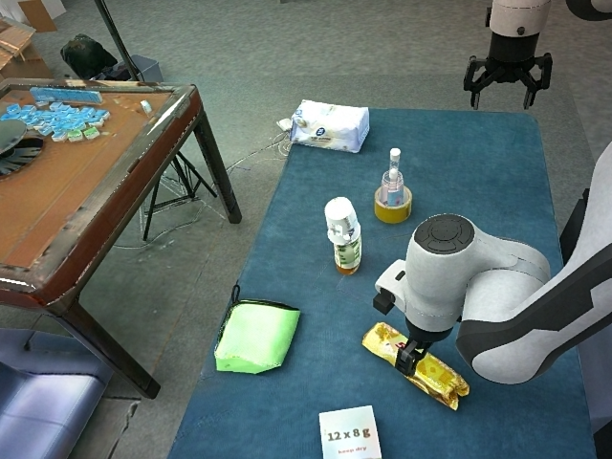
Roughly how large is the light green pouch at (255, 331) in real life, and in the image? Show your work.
Physical size: about 16.2 cm
Edge pixels: (243, 371), (266, 300)
Apparent size = sqrt((266 - 243)^2 + (371 - 300)^2) = 75 px
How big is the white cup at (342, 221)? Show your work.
Physical size: about 10.2 cm
Edge pixels: (339, 197), (346, 244)
Apparent size = sqrt((346 - 339)^2 + (244 - 197)^2) = 48 px
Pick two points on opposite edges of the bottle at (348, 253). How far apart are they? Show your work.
Physical size: about 5.9 cm
Edge pixels: (334, 253), (361, 253)
Apparent size = 361 - 334 = 27 px
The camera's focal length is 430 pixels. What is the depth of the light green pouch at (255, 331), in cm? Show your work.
Depth = focal length * physical size / apparent size = 430 * 16.2 / 75 = 92.9 cm
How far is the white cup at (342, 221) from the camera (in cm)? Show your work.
Depth = focal length * physical size / apparent size = 430 * 10.2 / 48 = 91.4 cm
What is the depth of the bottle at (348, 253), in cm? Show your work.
Depth = focal length * physical size / apparent size = 430 * 5.9 / 27 = 94.0 cm
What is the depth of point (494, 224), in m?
1.034
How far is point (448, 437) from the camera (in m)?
0.743
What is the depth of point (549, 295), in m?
0.406
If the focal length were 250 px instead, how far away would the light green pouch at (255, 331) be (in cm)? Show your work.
Depth = focal length * physical size / apparent size = 250 * 16.2 / 75 = 54.0 cm
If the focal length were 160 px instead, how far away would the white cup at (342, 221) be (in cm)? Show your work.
Depth = focal length * physical size / apparent size = 160 * 10.2 / 48 = 34.0 cm
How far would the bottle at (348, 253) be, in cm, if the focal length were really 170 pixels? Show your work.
Depth = focal length * physical size / apparent size = 170 * 5.9 / 27 = 37.1 cm
